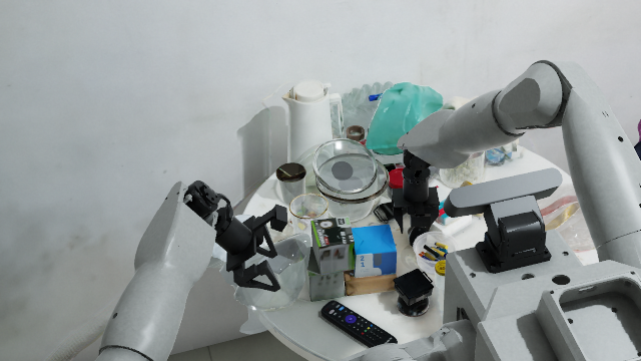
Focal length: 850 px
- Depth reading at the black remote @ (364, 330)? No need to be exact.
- 1.8 m
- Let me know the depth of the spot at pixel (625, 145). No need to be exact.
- 1.4 m
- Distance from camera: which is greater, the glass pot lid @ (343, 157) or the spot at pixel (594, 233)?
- the glass pot lid @ (343, 157)
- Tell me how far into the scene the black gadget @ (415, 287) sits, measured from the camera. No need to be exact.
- 1.8 m
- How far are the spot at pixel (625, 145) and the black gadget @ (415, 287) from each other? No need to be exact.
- 0.6 m
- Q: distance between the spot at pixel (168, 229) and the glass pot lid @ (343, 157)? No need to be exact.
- 0.8 m
